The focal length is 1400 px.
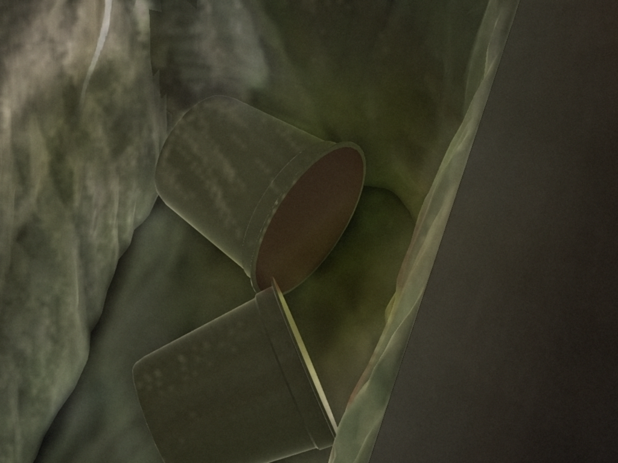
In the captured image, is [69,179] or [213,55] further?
[213,55]

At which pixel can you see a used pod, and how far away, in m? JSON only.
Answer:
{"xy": [207, 410], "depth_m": 0.357}

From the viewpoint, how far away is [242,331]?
36.3cm

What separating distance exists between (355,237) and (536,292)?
9.42 inches

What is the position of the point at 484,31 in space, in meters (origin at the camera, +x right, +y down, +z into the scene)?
(0.038, -0.043, 0.301)

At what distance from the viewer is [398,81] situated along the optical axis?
365 mm

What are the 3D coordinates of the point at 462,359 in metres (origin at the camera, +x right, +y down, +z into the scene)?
(0.022, 0.018, 0.198)

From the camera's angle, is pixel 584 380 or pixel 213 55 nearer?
pixel 584 380

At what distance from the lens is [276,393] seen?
35.6 cm

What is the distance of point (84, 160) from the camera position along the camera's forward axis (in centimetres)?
36.2

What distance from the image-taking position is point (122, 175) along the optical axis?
1.293 feet

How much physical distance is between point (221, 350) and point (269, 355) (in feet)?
0.043

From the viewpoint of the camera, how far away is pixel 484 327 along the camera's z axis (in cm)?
19.4

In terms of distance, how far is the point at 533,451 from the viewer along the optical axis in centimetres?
15.9

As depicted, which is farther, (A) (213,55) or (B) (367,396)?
(A) (213,55)

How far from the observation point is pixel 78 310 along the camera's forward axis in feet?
1.274

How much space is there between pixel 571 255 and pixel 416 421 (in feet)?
0.142

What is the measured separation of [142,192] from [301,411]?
9.3 cm
